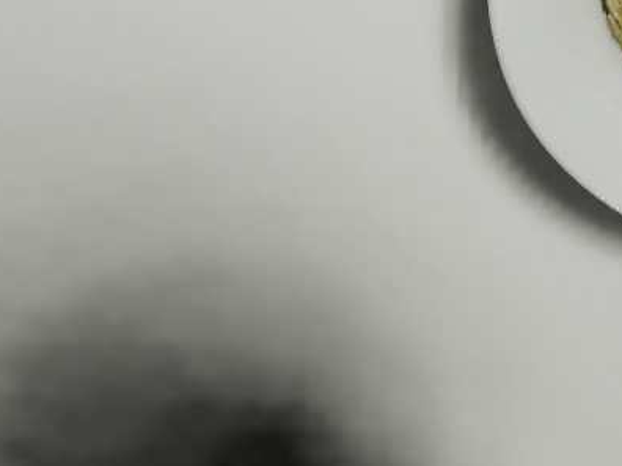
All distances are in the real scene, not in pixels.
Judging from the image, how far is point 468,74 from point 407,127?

Straight line: 2.5 cm.

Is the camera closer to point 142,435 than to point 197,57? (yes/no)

No

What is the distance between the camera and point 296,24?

20.6 cm, roughly.

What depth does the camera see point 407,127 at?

Roughly 22.0 cm from the viewpoint.

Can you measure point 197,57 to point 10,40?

Approximately 5.9 cm.

